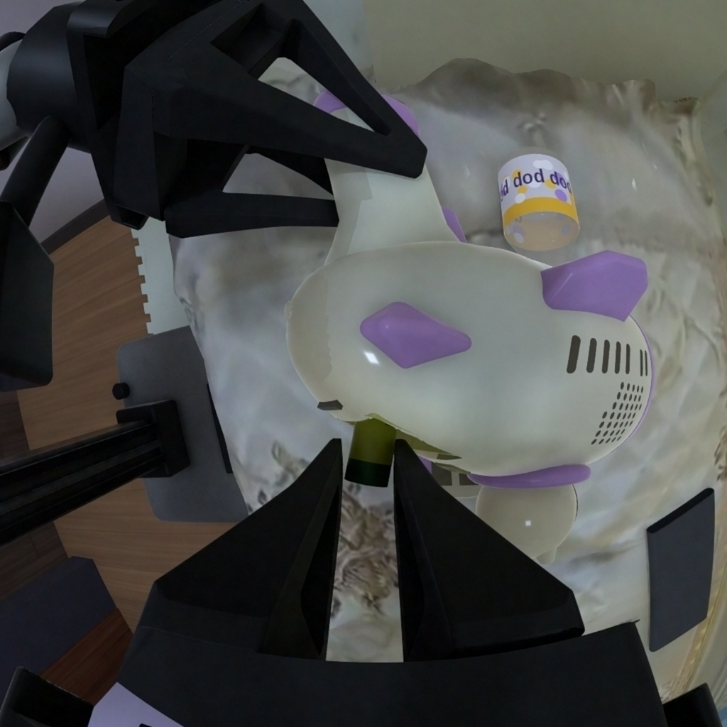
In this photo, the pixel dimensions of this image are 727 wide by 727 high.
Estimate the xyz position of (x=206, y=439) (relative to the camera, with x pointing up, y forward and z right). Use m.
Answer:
(-0.166, 0.749, -0.341)

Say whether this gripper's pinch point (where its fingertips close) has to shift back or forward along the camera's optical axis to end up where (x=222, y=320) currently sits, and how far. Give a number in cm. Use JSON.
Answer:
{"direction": "forward", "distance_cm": 9.2}

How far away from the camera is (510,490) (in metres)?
0.118

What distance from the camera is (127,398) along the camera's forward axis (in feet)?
2.539

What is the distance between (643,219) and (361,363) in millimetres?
212

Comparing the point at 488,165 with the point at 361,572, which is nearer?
the point at 488,165

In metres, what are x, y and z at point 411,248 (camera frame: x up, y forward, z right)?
(0.030, 0.094, 0.013)

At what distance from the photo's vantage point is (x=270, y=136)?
0.265 feet

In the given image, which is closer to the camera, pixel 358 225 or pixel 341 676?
pixel 341 676

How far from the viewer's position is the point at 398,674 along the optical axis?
32 millimetres

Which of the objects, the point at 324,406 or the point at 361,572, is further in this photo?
the point at 361,572

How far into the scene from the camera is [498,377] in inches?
3.46

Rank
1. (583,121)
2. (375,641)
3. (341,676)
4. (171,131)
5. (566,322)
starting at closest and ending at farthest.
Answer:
(341,676) < (171,131) < (566,322) < (583,121) < (375,641)

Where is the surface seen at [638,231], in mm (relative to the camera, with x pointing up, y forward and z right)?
(79, 171, 166)

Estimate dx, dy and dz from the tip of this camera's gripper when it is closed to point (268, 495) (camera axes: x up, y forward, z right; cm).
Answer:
(-5.2, 9.6, -5.9)

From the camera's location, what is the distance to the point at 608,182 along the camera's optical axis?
16.9cm

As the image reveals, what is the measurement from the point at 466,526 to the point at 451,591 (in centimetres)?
1.8

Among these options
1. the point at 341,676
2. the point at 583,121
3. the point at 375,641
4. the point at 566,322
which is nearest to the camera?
the point at 341,676

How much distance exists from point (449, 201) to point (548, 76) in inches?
4.06

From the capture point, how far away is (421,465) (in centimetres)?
8.9

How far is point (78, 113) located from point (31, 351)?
0.238 feet

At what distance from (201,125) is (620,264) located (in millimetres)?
118

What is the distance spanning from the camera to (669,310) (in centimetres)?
17.2

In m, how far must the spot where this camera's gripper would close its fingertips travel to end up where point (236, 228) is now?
0.093

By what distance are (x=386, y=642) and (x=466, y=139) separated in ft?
1.073

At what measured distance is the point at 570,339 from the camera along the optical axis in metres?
0.091

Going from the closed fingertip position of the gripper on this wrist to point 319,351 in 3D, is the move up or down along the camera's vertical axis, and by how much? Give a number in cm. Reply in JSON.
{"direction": "up", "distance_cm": 3.1}
